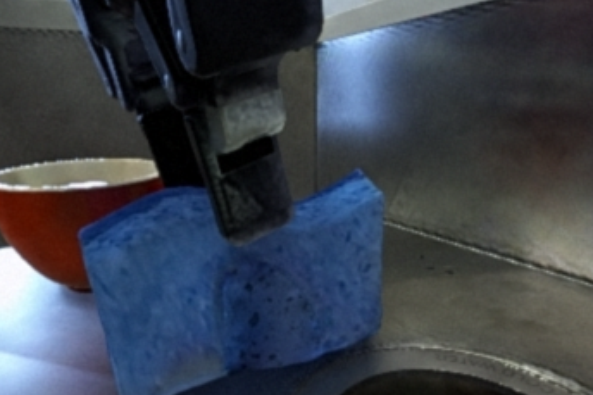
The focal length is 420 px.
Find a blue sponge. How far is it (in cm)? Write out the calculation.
Pixel: (209, 325)
Edge pixels: (100, 317), (382, 230)
Span in pixels = sqrt((382 - 100)^2 + (317 - 230)^2) = 295 px
True span ≈ 10.7 cm
Distance = focal length * true span / span in pixels = 420 * 10.7 / 295 = 15.2 cm
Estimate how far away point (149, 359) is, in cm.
14.1
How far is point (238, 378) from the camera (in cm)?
16.6
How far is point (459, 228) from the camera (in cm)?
27.9
